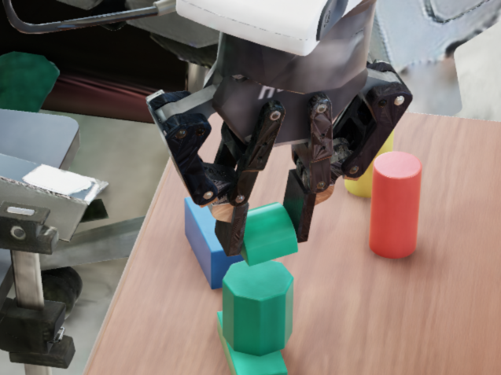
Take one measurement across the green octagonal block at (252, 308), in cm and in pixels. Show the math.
Actual size ~ 4.0 cm
Opposite edges: (222, 308), (293, 308)
Size in the image = 293 - 222 = 71 px
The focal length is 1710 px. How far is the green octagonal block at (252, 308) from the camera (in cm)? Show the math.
Distance from the camera = focal length * actual size / size in the image = 1710 * 4.0 / 71 = 96.3 cm
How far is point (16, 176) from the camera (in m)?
1.163
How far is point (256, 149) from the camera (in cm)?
85.6
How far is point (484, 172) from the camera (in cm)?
114.0
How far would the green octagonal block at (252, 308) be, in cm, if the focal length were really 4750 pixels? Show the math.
Distance from the camera = focal length * actual size / size in the image = 4750 * 4.0 / 71 = 267.6 cm
